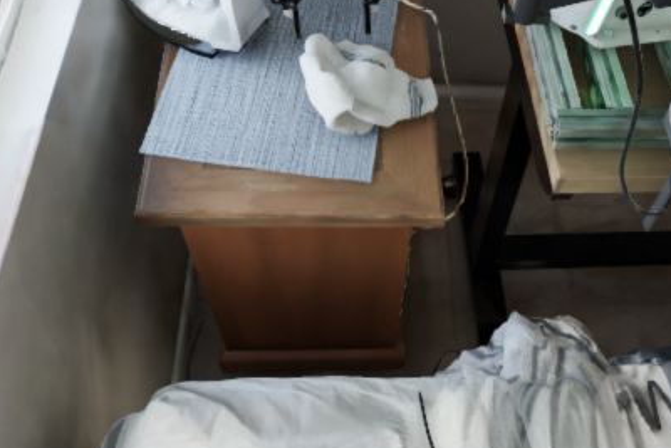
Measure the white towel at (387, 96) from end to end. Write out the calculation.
True size ~ 20.0 cm
Endpoints: (303, 76), (434, 108)
Size in the image = sqrt((434 - 303)**2 + (108 - 76)**2) = 135 px
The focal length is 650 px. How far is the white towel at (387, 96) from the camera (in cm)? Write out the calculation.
Depth = focal length * true size / size in the image = 650 * 20.0 / 135 = 96.3 cm
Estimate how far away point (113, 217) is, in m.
1.022
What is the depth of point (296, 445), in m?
0.726
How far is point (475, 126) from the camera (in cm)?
186.7
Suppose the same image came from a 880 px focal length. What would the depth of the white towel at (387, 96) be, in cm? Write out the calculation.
Depth = focal length * true size / size in the image = 880 * 20.0 / 135 = 130.4 cm
